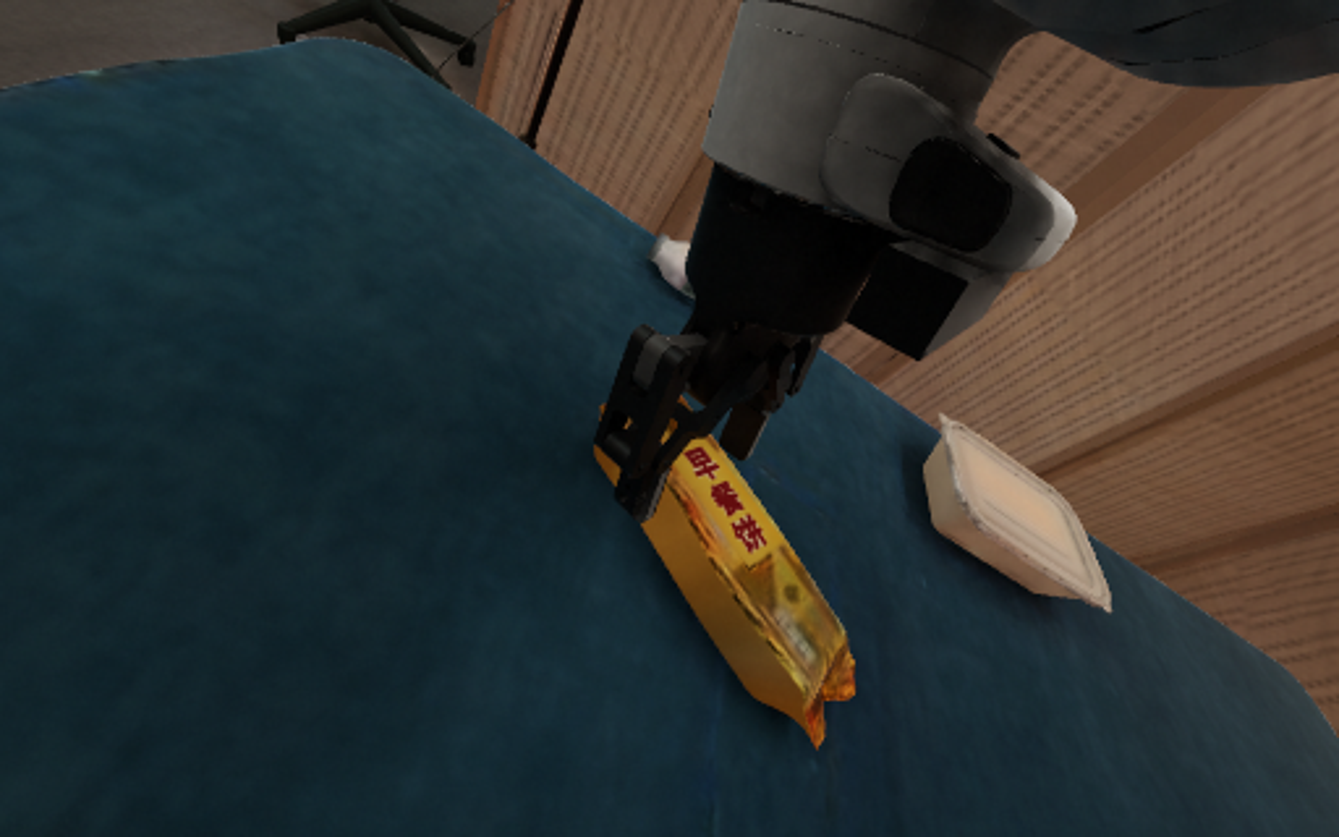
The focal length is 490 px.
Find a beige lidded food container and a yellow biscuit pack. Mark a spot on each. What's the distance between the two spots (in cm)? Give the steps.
Beige lidded food container: at (950, 524), depth ≈ 42.9 cm
Yellow biscuit pack: at (796, 660), depth ≈ 24.2 cm
Difference across the image ≈ 18.4 cm
Depth difference = 42.9 - 24.2 = 18.7 cm
Distance = √(difference across the image² + depth difference²) = √(18.4² + 18.7²) = 26.2 cm
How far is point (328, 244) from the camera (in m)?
0.29
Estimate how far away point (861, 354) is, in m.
0.94
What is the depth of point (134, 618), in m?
0.17
